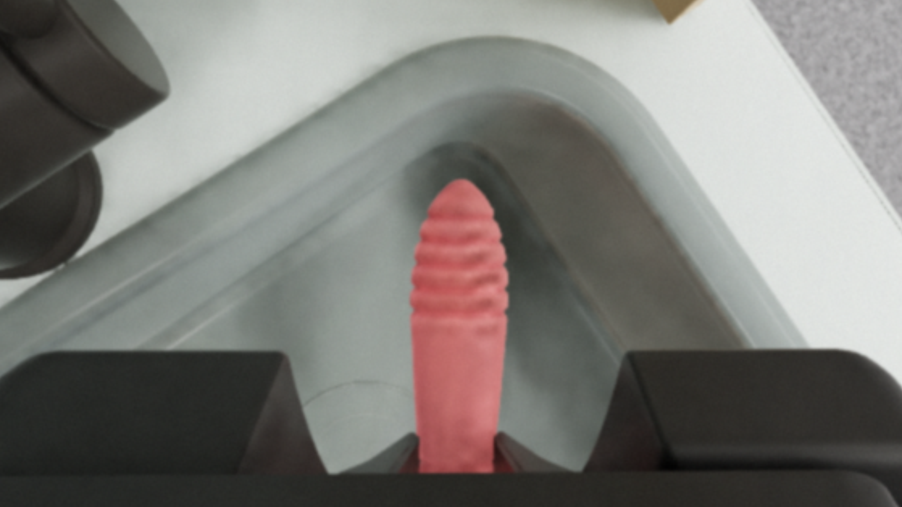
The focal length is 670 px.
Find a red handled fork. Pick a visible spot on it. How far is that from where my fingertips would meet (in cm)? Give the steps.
Where the fingertips would meet: at (452, 448), depth ≈ 15.5 cm
Red handled fork: at (468, 380), depth ≈ 14.6 cm
Forward = object depth - fingertip depth = 14.6 - 15.5 = -0.9 cm
Right of the fingertips ≈ 0.4 cm
Down from the fingertips ≈ -1.8 cm
Total distance = √(forward² + right² + down²) = √((-0.9)² + 0.4² + (-1.8)²) = 2.1 cm
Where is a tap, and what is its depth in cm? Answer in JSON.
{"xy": [81, 55], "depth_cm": 9.8}
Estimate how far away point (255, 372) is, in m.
0.05
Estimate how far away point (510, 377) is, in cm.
21.1
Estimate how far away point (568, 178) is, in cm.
17.3
